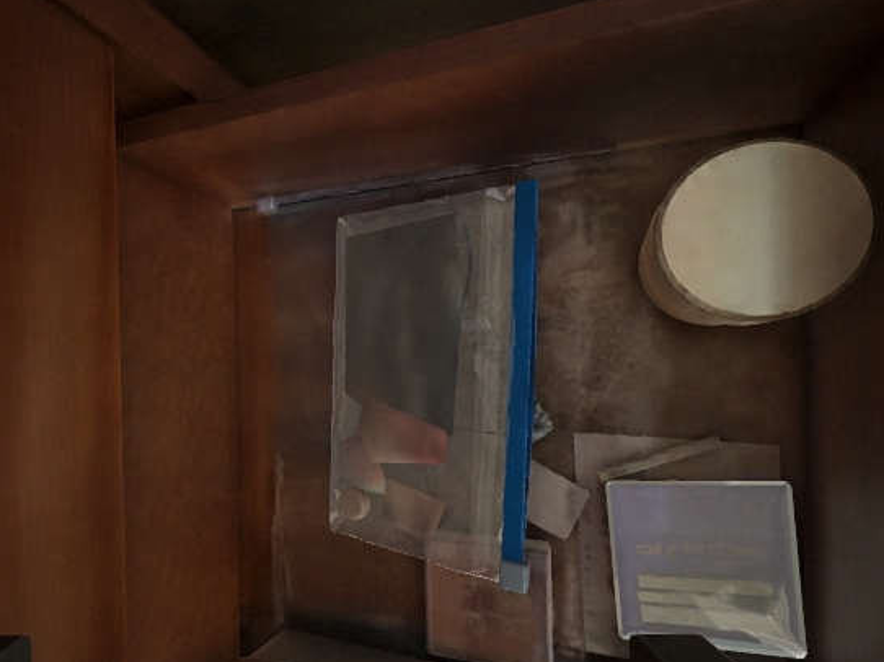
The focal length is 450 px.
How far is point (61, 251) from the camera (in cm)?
16.5
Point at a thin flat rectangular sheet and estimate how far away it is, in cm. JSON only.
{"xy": [609, 449], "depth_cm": 23.3}
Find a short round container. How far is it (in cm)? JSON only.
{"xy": [676, 297], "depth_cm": 18.3}
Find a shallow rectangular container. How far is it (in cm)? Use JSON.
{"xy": [685, 550], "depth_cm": 21.6}
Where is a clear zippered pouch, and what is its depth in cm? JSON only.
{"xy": [437, 421], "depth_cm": 23.6}
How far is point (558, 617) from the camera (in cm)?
24.7
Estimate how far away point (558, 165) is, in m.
0.241
